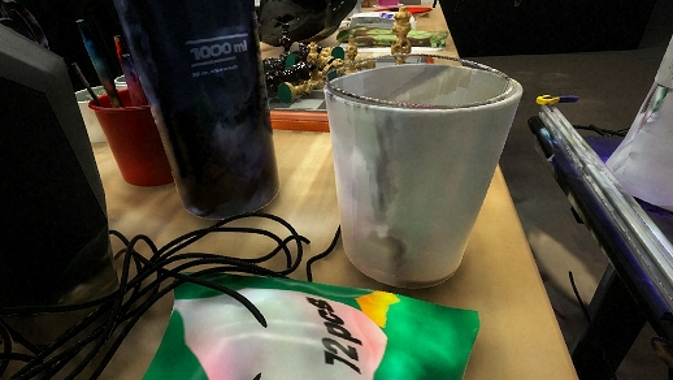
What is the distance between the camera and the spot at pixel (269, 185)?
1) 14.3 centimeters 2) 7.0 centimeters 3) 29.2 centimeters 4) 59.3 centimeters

3

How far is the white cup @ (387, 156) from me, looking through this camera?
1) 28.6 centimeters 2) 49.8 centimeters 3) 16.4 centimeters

3

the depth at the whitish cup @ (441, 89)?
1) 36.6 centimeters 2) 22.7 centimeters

2

